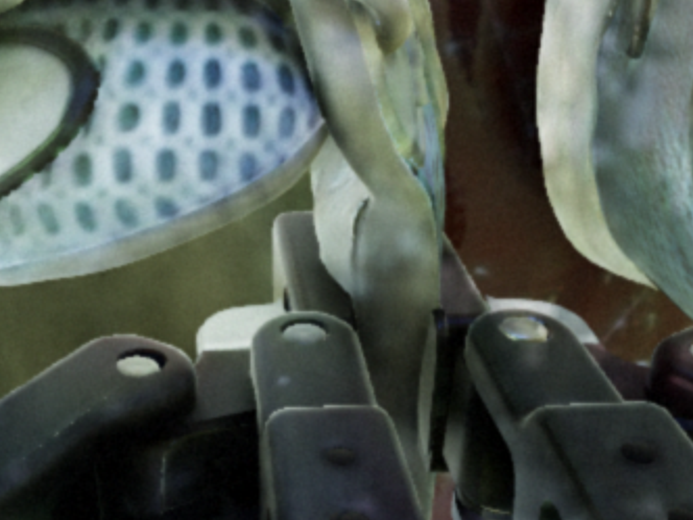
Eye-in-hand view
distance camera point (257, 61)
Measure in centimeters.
About 10.3 cm.

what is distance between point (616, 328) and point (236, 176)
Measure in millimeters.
About 238 mm, straight-line.

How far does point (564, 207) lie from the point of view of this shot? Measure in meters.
Estimated at 0.269 m.

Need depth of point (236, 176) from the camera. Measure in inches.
Approximately 3.9 in.

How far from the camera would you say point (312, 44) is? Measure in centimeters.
Estimated at 10.3 cm.

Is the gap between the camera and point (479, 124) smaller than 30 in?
yes

